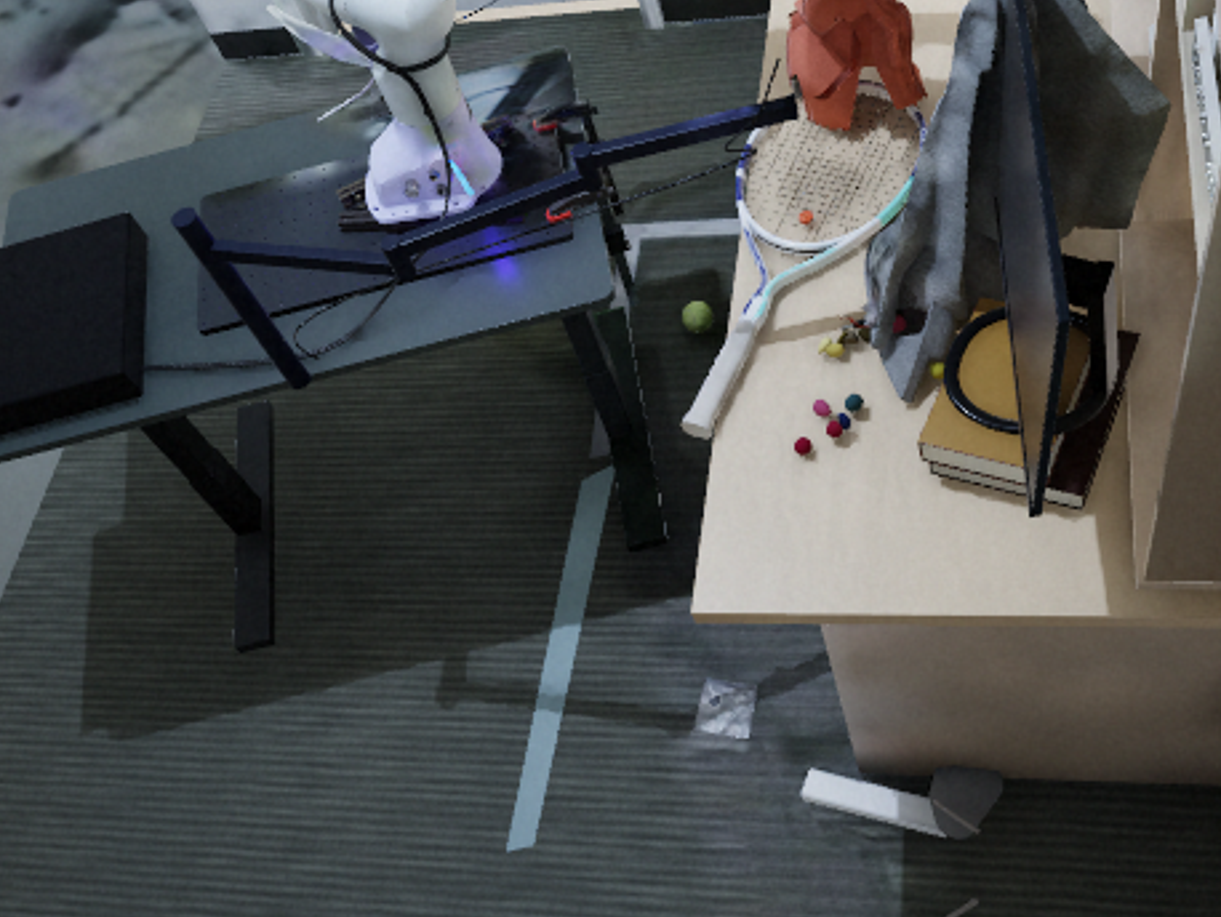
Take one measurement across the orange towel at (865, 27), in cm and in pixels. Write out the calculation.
Actual size ≈ 18.6 cm
Edge pixels: (786, 43), (911, 18)
Size in pixels = √((911 − 786)² + (43 − 18)²) = 127 px
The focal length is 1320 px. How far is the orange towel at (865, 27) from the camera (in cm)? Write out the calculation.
Distance = focal length × actual size ÷ size in pixels = 1320 × 18.6 ÷ 127 = 193.3 cm
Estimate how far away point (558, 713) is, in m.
2.490
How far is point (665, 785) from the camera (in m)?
2.379
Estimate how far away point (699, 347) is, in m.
2.863
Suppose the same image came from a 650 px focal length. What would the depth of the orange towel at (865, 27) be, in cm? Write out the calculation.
Distance = focal length × actual size ÷ size in pixels = 650 × 18.6 ÷ 127 = 95.2 cm
